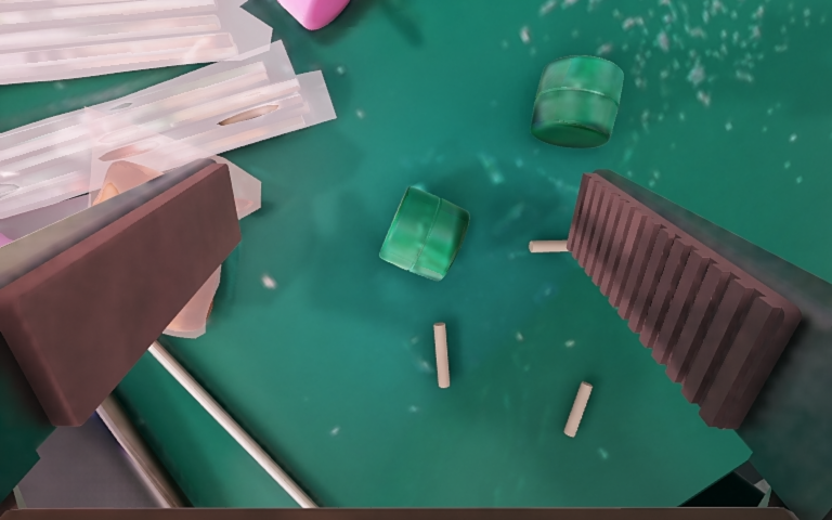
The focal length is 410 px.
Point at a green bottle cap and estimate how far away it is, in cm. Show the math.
Location: (576, 113)
Edge pixels: (568, 147), (586, 55)
Span in the image = sqrt((586 - 568)**2 + (147 - 55)**2) = 94 px
Real span ~ 3.7 cm
Distance from the camera = focal length * real span / span in the image = 410 * 3.7 / 94 = 16.1 cm
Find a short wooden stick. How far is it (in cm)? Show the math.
Location: (441, 354)
Edge pixels: (439, 322), (444, 387)
Span in the image = sqrt((444 - 439)**2 + (387 - 322)**2) = 65 px
Real span ~ 3.1 cm
Distance from the camera = focal length * real span / span in the image = 410 * 3.1 / 65 = 19.6 cm
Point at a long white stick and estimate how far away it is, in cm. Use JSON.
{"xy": [293, 492], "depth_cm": 18.8}
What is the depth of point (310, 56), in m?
0.168
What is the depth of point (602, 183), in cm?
8.7
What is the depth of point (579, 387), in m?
0.202
